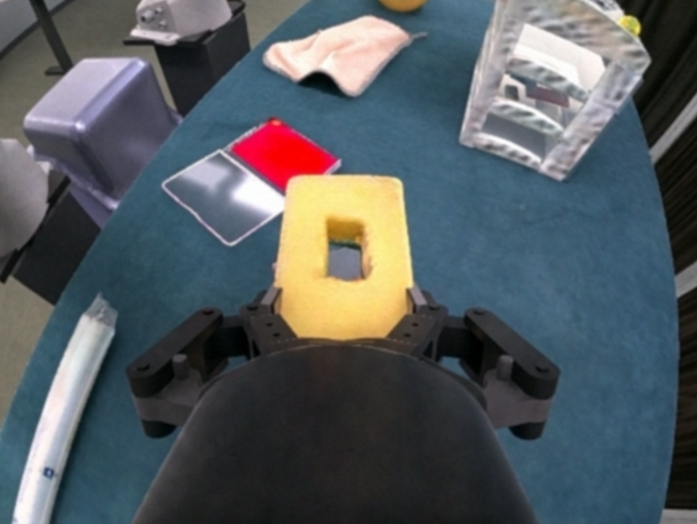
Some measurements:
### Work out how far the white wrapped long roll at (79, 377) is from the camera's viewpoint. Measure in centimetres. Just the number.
26.6

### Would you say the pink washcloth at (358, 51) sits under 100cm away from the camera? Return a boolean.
true

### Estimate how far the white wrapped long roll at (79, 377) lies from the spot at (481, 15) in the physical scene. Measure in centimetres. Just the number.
91.2

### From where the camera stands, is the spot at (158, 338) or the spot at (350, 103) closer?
spot at (158, 338)

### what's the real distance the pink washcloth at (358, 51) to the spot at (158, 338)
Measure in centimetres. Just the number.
48.3

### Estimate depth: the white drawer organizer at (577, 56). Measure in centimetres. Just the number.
29.5

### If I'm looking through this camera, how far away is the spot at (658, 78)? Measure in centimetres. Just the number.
67.2

